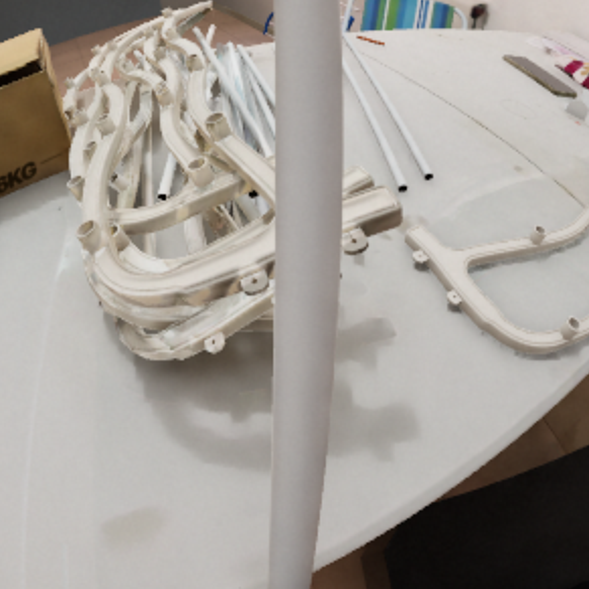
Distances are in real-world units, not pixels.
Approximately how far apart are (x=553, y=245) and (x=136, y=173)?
43.0 cm

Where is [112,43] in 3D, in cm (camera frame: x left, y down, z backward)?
(24.6, -35.6, -48.5)

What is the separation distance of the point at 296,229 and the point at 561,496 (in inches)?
35.44

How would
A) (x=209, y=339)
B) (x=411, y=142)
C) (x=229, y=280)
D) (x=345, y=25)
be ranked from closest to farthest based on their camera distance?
(x=229, y=280) → (x=209, y=339) → (x=411, y=142) → (x=345, y=25)

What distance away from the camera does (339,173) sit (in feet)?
0.205

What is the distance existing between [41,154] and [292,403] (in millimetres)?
476

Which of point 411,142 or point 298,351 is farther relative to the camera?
point 411,142

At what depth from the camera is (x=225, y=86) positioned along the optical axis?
494mm

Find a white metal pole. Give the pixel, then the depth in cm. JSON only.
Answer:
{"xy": [318, 41], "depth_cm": 5.5}

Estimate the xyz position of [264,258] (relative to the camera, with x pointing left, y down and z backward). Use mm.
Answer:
(14, -16, -190)

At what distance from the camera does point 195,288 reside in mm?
188

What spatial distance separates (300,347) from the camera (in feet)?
0.220

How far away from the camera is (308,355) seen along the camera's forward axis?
0.067 m

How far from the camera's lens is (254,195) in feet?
1.085

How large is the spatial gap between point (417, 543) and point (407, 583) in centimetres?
7.4

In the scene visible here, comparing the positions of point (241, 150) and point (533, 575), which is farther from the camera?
point (533, 575)

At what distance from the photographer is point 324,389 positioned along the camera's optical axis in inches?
2.77

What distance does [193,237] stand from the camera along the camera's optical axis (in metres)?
0.315
